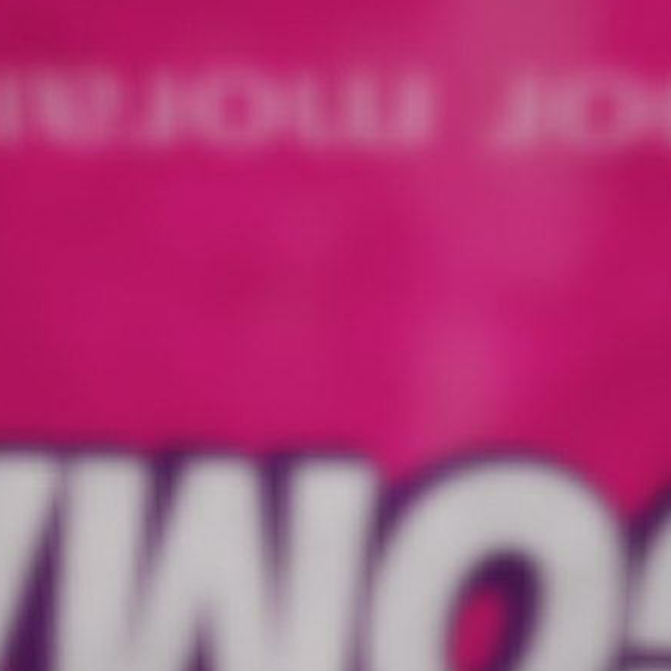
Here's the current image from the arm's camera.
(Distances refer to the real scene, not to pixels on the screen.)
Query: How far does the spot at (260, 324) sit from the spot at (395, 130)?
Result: 0.008 metres
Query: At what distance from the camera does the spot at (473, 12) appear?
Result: 0.037 metres
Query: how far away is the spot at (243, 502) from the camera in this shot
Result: 0.042 metres
